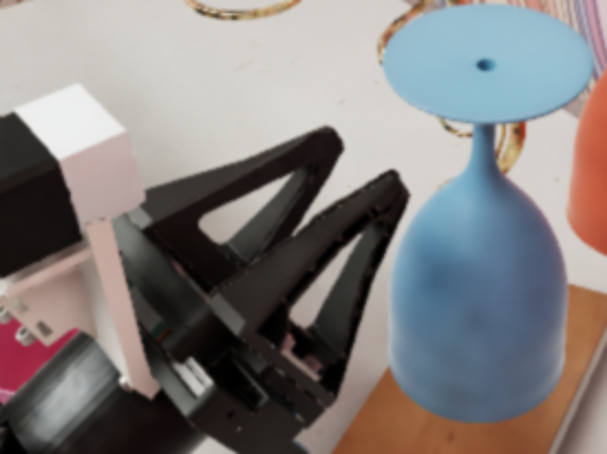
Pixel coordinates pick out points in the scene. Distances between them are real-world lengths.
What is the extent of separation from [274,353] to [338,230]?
45 millimetres

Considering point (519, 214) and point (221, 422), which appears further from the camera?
point (519, 214)

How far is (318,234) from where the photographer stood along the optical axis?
1.055 feet

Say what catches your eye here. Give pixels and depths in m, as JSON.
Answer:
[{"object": "blue wine glass", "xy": [488, 289], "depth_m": 0.392}]

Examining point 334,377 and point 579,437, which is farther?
point 579,437

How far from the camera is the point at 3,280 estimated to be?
10.80 inches

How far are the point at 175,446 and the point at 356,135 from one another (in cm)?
60.2

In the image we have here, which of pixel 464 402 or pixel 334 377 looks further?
pixel 464 402

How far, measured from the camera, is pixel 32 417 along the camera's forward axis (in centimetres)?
32.5

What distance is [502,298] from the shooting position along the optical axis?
0.39 m

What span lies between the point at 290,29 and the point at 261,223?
0.73 m

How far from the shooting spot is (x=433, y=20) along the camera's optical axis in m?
0.37

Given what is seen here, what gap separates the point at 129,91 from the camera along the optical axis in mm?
1013

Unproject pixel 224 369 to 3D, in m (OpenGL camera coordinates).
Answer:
(-0.026, -0.046, -0.325)

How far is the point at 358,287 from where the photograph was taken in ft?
1.12

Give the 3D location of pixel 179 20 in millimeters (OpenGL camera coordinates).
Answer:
(-138, 231, -1119)

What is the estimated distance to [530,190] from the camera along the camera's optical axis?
0.81 m

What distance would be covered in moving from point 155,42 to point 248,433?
0.83 metres
